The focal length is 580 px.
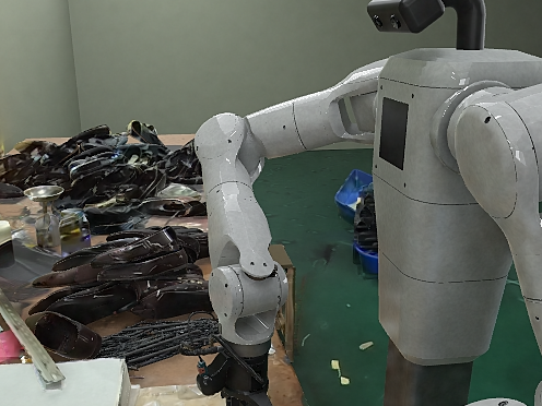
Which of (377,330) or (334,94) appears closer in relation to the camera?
(334,94)

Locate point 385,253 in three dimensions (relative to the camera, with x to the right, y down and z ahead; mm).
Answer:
(165, 74, 842)

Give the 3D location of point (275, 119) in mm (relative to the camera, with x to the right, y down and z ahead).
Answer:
(8, -141, 995)

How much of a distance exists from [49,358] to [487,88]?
0.89 m

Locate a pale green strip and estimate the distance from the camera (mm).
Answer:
(37, 348), 1126 mm

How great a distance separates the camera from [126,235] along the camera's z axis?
154.3 centimetres

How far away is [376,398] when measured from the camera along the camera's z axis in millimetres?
2247

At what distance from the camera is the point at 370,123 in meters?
0.94

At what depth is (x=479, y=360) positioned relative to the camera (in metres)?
2.53

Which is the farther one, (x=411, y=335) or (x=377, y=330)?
(x=377, y=330)

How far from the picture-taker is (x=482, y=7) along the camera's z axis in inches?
28.78

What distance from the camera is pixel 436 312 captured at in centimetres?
76.8

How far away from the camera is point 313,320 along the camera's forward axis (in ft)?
9.42

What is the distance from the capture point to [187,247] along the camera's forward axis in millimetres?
1557

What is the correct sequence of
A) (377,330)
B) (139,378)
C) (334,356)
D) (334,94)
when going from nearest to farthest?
(334,94) → (139,378) → (334,356) → (377,330)

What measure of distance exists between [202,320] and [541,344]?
90.0 cm

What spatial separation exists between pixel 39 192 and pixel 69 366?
96.6 cm

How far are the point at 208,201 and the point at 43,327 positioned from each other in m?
0.60
